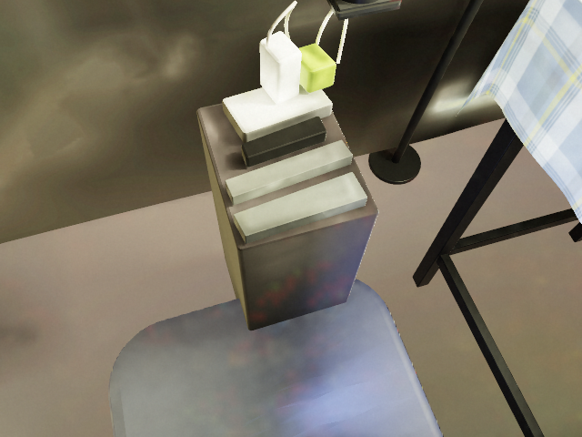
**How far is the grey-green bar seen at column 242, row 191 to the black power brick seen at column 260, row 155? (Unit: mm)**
60

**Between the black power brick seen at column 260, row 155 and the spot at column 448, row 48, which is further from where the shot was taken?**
spot at column 448, row 48

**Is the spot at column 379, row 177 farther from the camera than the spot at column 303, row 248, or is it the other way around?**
spot at column 379, row 177

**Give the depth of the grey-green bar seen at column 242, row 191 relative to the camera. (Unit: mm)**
622

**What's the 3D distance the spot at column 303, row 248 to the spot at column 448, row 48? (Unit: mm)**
616

